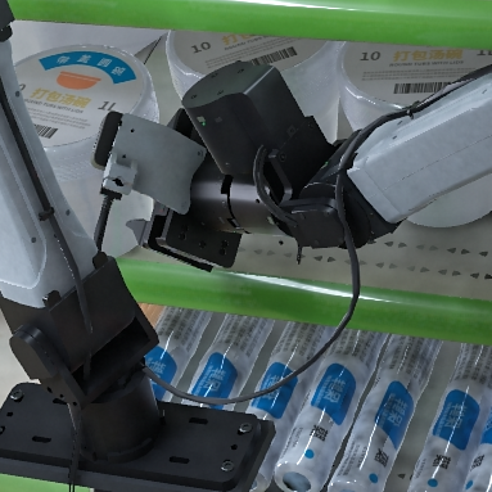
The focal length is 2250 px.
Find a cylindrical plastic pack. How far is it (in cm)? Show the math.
Pixel: (396, 407)
Edge pixels: (362, 406), (408, 425)
Apparent span = sqrt((408 - 362)^2 + (425 - 406)^2) = 50 px
Actual span ≈ 4.3 cm
Depth = focal length * actual span / apparent span = 2250 * 4.3 / 50 = 193.5 cm
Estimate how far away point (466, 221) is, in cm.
176.0
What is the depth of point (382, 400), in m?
1.956
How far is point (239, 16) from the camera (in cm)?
157.8
